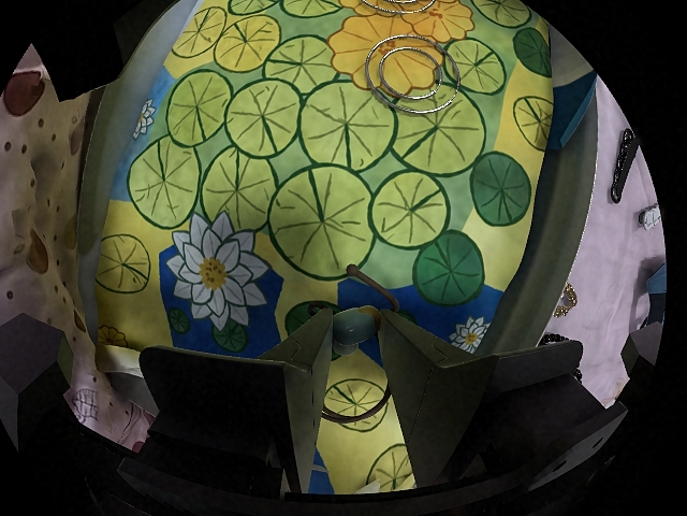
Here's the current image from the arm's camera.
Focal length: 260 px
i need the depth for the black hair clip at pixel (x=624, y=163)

Roughly 3.8 inches from the viewpoint.

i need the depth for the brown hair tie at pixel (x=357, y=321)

Roughly 3.9 inches from the viewpoint.

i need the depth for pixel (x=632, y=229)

Roughly 4.4 inches from the viewpoint.

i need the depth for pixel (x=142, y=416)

Roughly 5.3 inches from the viewpoint.

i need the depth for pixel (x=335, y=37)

Roughly 4.2 inches from the viewpoint.

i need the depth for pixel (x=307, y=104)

Roughly 4.5 inches from the viewpoint.

